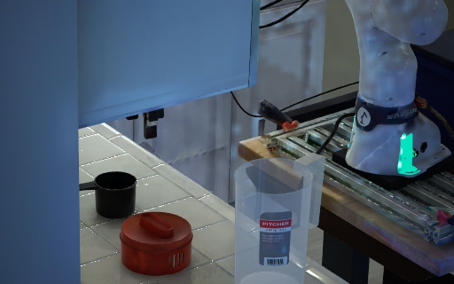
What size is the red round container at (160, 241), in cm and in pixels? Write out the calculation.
Real size: about 11.8 cm
Opposite edges: (120, 244), (191, 244)
Size in the image = 191 - 120 = 71 px
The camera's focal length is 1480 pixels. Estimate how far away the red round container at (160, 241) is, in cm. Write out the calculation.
Distance from the camera = focal length * real size / size in the image = 1480 * 11.8 / 71 = 246.0 cm
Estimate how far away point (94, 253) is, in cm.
252.2
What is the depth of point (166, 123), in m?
4.222
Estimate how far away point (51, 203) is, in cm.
178.5
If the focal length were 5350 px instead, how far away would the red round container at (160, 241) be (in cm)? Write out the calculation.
Distance from the camera = focal length * real size / size in the image = 5350 * 11.8 / 71 = 889.2 cm
